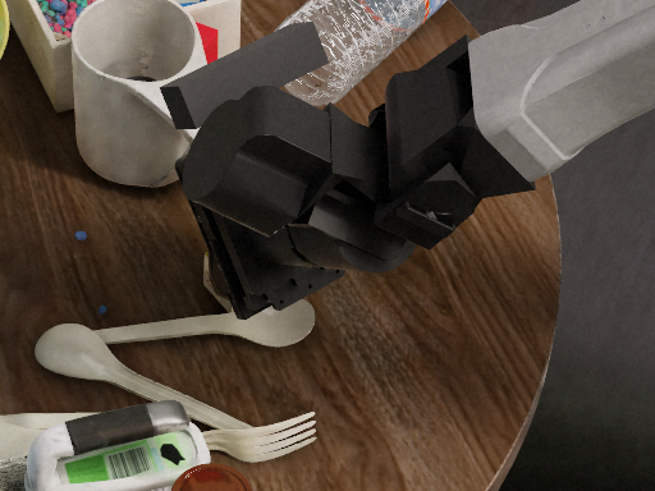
What's the depth to the scrub brush at (x=55, y=464)?
1) 1.87 metres
2) 2.91 metres
3) 0.77 metres
4) 1.20 metres
4
3 metres — is the spoon at (x=71, y=353) closer than that to the camera?
1) No
2) Yes
2
How much distance separates the camera from the fork at (x=232, y=445)?
1) 0.82 metres
2) 0.54 metres
3) 1.26 metres
4) 0.35 metres
3
If I'm looking through this camera, how far away is the surface at (x=197, y=457)?
1) 1.23 metres
2) 0.86 metres
1
If you measured from the camera, would the surface at (x=280, y=161) or the surface at (x=26, y=264) be closer?
1) the surface at (x=26, y=264)
2) the surface at (x=280, y=161)
2
How much distance lies between the scrub brush at (x=55, y=464) and the surface at (x=26, y=264), point to point?
1) 0.38 metres
2) 0.19 metres
2
